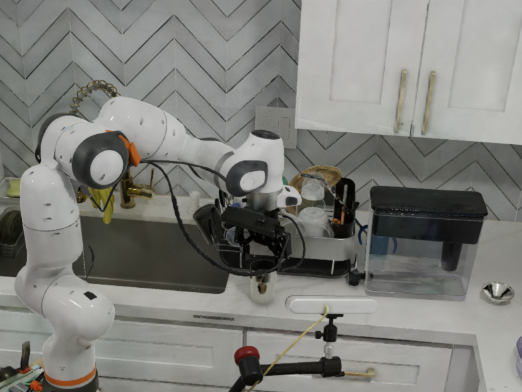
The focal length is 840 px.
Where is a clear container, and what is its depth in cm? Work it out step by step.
Location: (420, 265)
Edges: (366, 243), (473, 264)
Size in the image = sqrt((473 - 366)^2 + (264 - 243)^2) = 109 px
Real size ≈ 27.5 cm
Distance = focal length * real size / size in the image = 840 * 27.5 / 109 = 211.9 cm
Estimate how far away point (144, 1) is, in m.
2.318
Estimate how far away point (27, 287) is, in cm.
173.6
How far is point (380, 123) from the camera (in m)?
2.118
